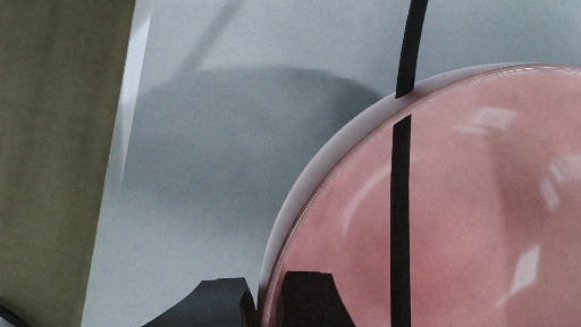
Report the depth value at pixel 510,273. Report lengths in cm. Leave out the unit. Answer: 21
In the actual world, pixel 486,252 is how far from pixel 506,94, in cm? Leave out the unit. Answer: 6
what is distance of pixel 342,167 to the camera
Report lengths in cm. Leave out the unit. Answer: 13
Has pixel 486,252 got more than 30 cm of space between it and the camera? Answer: Nope.
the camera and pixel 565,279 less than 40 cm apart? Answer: Yep.
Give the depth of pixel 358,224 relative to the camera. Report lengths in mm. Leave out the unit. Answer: 191
